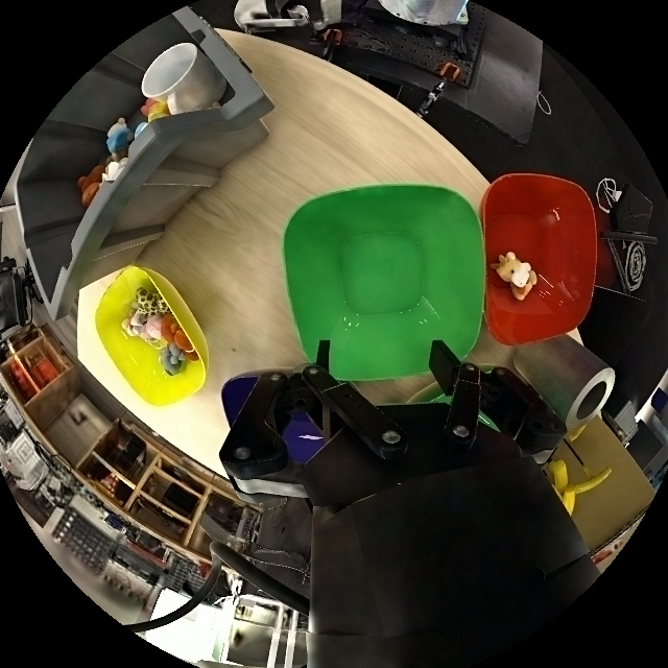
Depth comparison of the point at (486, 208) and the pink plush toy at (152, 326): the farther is the pink plush toy at (152, 326).
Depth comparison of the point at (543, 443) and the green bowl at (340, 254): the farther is the green bowl at (340, 254).
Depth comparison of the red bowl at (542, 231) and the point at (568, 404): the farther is the red bowl at (542, 231).
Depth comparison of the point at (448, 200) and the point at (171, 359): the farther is the point at (171, 359).
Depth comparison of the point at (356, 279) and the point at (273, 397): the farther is the point at (356, 279).
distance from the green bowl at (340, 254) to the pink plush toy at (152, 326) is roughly thirty centimetres
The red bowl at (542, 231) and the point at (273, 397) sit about thirty-nine centimetres from each other.
